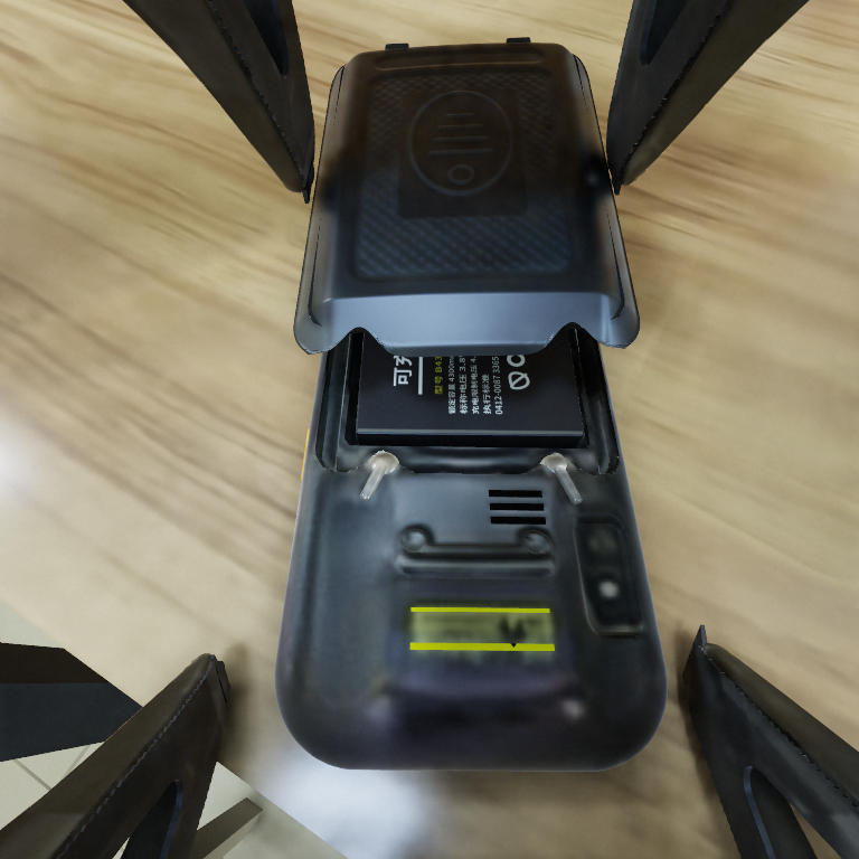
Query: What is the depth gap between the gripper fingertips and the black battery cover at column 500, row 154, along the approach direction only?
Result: Roughly 1.9 in.
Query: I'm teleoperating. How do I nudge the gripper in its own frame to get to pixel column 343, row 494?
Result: The hand-frame displacement from the fingertips to pixel column 343, row 494 is 0.9 in left, 1.2 in up and 0.6 in forward.
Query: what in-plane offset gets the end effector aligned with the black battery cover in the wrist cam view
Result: 0.3 in right and 3.6 in up in the tool frame.
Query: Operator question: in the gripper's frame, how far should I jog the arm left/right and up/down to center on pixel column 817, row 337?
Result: To center pixel column 817, row 337 on the tool axis, the gripper moves 4.4 in right and 1.7 in up.
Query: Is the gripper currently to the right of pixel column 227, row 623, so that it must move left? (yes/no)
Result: yes
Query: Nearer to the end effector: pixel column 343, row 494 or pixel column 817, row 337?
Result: Closer one's pixel column 343, row 494.
